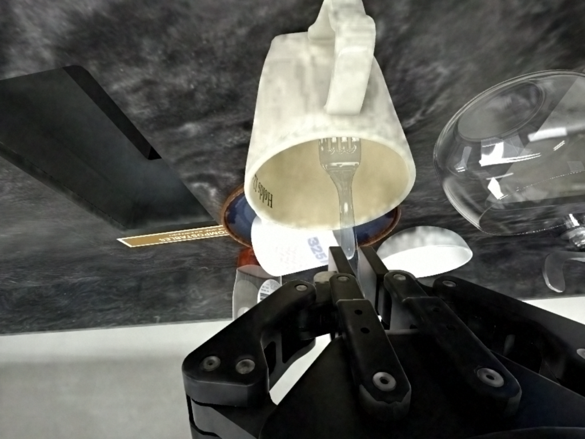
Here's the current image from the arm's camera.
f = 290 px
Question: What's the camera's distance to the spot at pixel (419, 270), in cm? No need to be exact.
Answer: About 51cm

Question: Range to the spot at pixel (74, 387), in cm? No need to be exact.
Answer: About 54cm

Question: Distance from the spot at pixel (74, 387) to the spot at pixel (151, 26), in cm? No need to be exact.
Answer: About 64cm

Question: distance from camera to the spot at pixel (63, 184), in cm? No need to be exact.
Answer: About 35cm

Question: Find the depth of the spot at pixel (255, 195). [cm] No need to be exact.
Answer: About 17cm

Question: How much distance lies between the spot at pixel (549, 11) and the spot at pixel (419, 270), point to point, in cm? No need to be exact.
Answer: About 39cm

